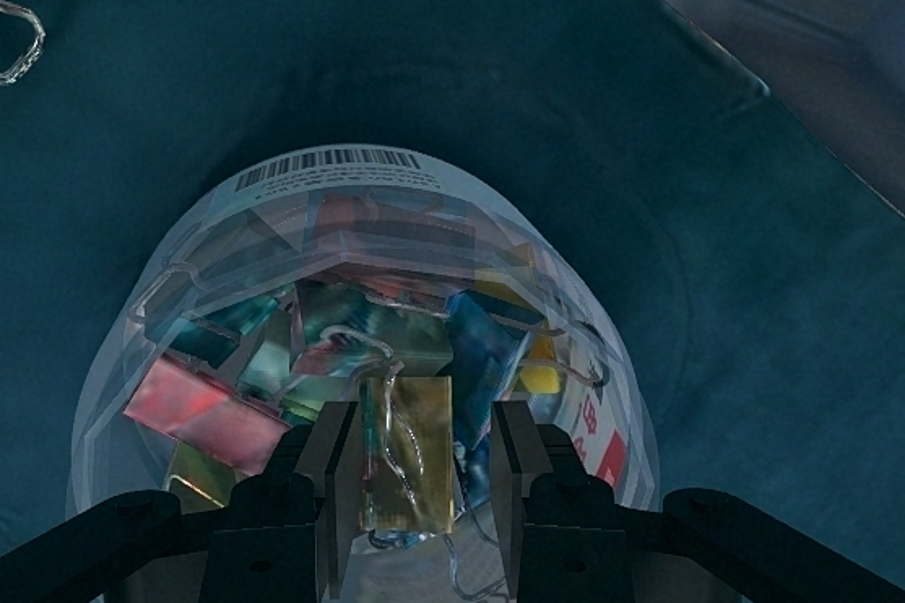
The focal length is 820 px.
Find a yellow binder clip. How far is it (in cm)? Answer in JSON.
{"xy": [402, 415], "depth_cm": 17.2}
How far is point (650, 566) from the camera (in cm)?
11.3
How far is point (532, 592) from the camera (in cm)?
8.6
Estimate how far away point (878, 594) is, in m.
0.09
